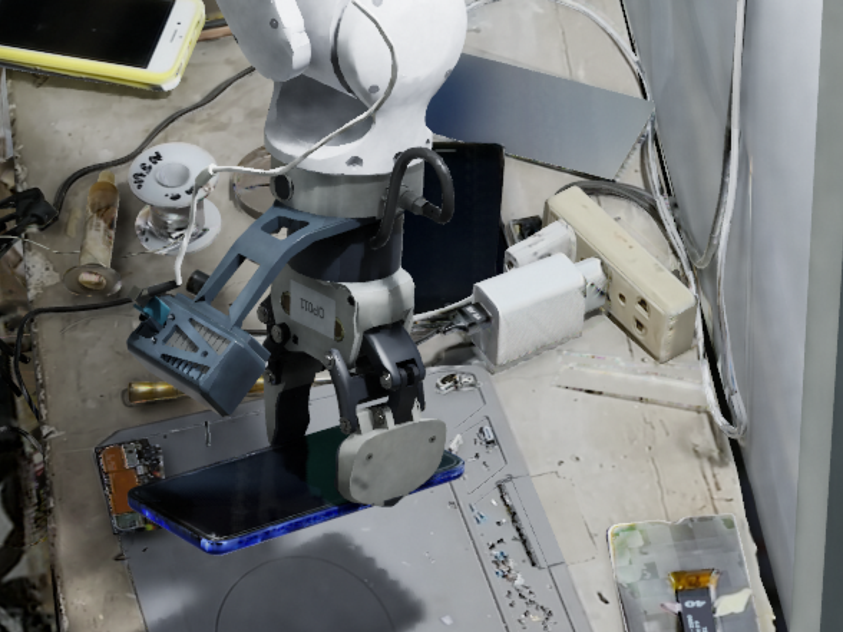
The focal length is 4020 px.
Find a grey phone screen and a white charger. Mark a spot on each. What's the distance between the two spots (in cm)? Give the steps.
Grey phone screen: pixel (711, 628), depth ~ 210.1 cm
White charger: pixel (526, 295), depth ~ 221.2 cm
Offset across the image ~ 20.1 cm
Depth offset = 221.2 - 210.1 = 11.1 cm
Total distance = sqrt(offset across the image**2 + depth offset**2) = sqrt(20.1**2 + 11.1**2) = 23.0 cm
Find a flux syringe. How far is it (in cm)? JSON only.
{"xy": [88, 277], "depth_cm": 229.6}
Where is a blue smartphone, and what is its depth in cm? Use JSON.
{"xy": [210, 502], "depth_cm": 198.2}
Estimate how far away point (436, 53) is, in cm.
190.1
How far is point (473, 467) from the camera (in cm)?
219.1
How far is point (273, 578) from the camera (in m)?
2.142
